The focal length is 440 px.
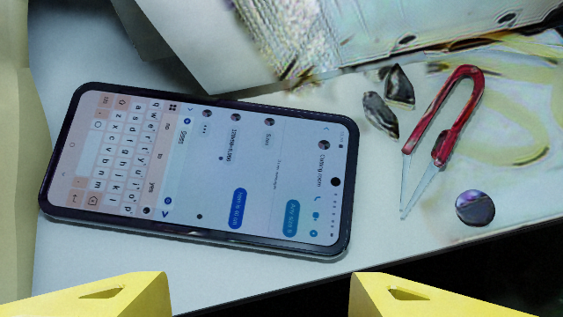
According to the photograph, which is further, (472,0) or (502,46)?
(502,46)

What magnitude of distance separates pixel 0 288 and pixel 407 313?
21.8 cm

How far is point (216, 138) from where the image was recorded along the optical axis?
24.1 centimetres

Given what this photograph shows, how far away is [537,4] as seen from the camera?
24.8 centimetres

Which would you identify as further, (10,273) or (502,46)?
(502,46)

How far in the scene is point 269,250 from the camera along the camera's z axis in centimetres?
22.6

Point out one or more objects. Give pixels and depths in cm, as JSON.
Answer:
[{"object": "smartphone", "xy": [299, 169], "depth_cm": 23.6}, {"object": "red snips", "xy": [439, 147], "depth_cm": 24.4}, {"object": "dark pointed block", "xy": [381, 121], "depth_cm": 25.0}, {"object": "button", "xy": [473, 213], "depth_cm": 23.6}]

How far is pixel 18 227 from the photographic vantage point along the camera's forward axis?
217 mm

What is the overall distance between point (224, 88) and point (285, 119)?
37mm

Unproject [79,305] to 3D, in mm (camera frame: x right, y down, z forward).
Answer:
(-28, 21, 63)

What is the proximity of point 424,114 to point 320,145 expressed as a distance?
0.062 m

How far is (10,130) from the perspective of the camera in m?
0.211

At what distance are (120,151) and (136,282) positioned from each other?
0.179 metres

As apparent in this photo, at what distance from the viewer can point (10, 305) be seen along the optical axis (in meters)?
0.062

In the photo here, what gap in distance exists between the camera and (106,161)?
236mm

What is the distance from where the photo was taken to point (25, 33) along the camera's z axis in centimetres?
19.4

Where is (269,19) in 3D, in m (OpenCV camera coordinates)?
(-0.005, -0.062, 0.198)

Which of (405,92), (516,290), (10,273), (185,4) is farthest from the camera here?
(516,290)
